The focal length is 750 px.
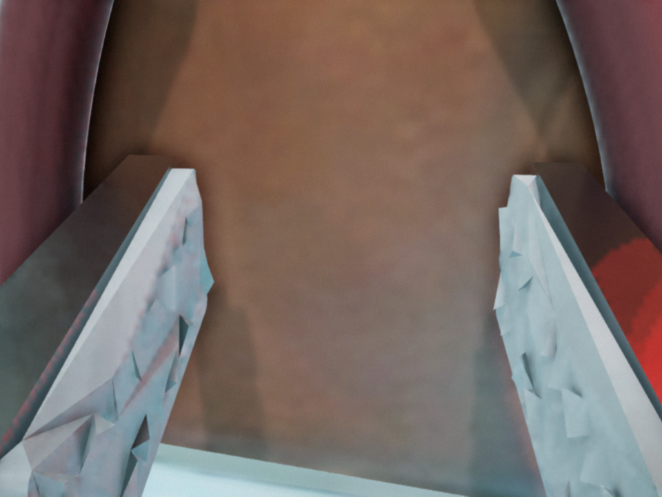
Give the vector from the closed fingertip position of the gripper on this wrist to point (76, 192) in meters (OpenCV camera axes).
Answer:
(-0.028, -0.005, 0.005)

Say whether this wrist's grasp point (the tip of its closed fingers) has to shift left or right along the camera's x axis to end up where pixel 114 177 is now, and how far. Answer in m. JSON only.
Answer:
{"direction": "left", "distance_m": 0.021}

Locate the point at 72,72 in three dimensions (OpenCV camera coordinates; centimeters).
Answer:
(-2.3, -1.6, 6.8)

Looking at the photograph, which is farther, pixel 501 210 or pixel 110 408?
pixel 501 210

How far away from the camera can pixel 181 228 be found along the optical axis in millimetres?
62

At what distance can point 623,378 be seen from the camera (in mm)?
41

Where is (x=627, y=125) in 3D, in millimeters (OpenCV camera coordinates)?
(27, -11, 67)

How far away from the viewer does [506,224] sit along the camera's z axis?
6.7cm

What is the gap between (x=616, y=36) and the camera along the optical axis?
63mm

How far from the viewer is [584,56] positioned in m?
0.067

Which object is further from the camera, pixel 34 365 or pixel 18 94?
pixel 18 94

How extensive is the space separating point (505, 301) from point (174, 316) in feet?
0.098

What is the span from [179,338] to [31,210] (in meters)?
0.022

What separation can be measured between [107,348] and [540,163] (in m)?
0.041

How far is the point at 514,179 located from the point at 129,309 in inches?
1.40

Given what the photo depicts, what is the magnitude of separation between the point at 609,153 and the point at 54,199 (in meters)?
0.054

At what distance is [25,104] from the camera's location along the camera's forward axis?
6.7cm

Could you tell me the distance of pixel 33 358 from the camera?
42 millimetres

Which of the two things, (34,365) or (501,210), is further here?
(501,210)

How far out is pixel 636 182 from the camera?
0.070m

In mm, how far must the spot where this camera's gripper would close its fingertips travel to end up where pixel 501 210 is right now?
14

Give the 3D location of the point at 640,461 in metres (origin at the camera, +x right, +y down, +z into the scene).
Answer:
(0.015, 0.010, 0.036)

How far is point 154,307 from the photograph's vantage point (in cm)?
5.2
